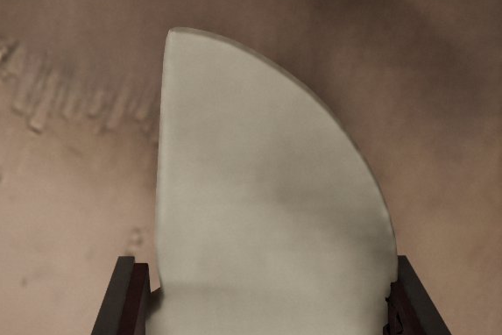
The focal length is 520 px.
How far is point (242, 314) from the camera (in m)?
0.11
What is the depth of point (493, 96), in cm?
14.6
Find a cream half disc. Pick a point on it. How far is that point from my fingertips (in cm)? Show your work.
Where the fingertips would meet: at (260, 295), depth ≈ 11.5 cm
Cream half disc: at (251, 230), depth ≈ 10.2 cm
Ahead = object depth - fingertip depth = 10.2 - 11.5 = -1.3 cm
Right of the fingertips ≈ -0.3 cm
Down from the fingertips ≈ -1.6 cm
Straight-line distance = √(ahead² + right² + down²) = √((-1.3)² + (-0.3)² + (-1.6)²) = 2.1 cm
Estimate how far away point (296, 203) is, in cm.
10.1
